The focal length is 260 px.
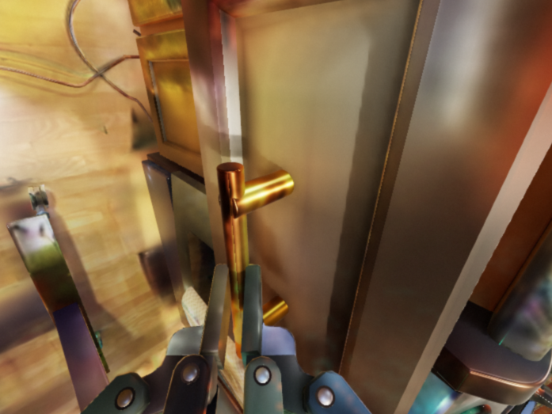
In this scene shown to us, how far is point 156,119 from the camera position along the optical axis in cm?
65.9

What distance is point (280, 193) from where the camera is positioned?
11.0cm

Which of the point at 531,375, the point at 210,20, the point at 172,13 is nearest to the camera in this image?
the point at 210,20

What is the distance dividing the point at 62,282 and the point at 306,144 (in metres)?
0.798

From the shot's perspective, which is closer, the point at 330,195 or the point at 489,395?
the point at 330,195

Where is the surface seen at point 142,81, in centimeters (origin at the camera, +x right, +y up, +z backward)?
(-38.4, 36.0, -73.8)

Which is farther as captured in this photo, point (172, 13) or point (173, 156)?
point (173, 156)

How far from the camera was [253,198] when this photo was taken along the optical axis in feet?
0.327

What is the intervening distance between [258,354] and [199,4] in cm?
14.8

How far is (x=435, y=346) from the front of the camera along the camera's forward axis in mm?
92

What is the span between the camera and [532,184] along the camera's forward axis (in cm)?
21.6

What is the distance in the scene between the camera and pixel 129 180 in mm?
805

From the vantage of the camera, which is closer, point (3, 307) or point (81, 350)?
point (81, 350)

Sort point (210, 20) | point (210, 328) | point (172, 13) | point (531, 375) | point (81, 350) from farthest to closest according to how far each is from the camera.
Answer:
point (81, 350), point (172, 13), point (531, 375), point (210, 20), point (210, 328)

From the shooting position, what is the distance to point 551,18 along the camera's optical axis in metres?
0.050

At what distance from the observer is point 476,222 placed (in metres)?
0.069

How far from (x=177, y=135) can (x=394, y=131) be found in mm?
611

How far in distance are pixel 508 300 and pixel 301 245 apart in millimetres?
218

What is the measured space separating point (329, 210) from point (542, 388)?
1.509 feet

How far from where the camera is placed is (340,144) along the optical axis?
0.316ft

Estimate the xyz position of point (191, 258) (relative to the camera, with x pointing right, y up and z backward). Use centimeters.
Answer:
(-22.5, -13.6, -67.8)

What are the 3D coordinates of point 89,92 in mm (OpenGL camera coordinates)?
(-484, 298, -660)

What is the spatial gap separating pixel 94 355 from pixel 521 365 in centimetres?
70.9
